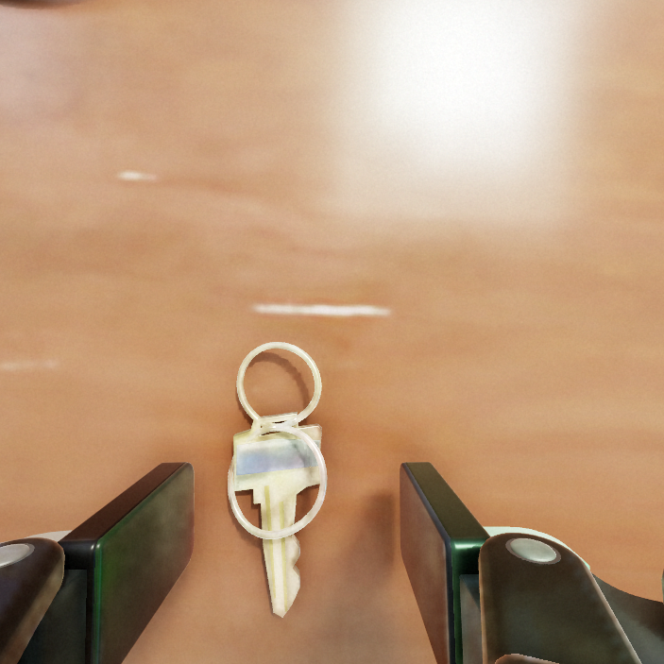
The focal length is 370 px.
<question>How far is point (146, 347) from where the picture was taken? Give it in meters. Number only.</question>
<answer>0.102</answer>
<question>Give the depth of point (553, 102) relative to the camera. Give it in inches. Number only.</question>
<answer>4.2</answer>
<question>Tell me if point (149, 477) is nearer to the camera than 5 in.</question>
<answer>Yes</answer>
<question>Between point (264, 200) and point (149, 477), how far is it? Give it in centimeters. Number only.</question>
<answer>7.4</answer>
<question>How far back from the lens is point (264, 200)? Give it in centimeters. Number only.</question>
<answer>10.4</answer>
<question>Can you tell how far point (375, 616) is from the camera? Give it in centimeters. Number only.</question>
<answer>10.3</answer>
